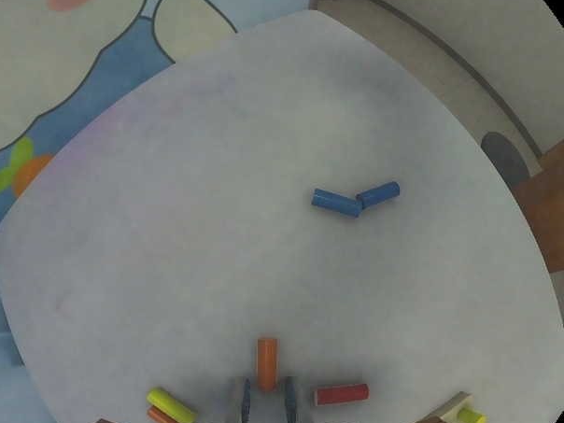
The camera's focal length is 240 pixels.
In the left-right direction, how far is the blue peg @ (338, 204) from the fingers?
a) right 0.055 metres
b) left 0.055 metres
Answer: a
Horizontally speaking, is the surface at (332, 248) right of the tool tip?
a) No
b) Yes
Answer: b
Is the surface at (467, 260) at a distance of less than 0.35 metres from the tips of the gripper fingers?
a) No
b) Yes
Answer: b
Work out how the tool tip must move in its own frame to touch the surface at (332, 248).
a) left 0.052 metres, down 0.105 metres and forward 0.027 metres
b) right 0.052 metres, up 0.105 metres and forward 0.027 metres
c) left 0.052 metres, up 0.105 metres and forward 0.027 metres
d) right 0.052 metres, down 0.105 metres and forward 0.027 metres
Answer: b
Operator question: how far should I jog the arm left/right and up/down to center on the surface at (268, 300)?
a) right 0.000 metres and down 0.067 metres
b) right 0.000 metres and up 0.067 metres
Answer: b
